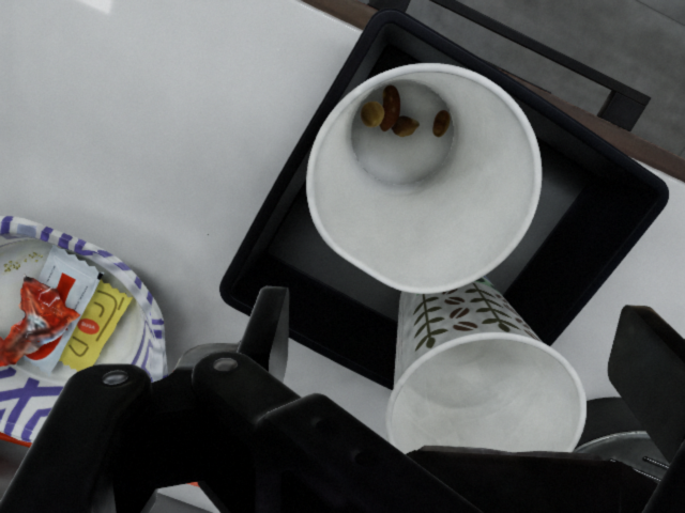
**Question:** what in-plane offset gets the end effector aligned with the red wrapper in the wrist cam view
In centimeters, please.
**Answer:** 21.4 centimetres to the left, 8.6 centimetres down

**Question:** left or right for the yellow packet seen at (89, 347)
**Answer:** left

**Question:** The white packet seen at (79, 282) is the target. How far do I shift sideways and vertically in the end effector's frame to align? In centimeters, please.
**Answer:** 18.9 centimetres to the left, 7.3 centimetres down

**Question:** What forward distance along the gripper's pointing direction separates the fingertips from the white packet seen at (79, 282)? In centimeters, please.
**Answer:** 18.1 centimetres

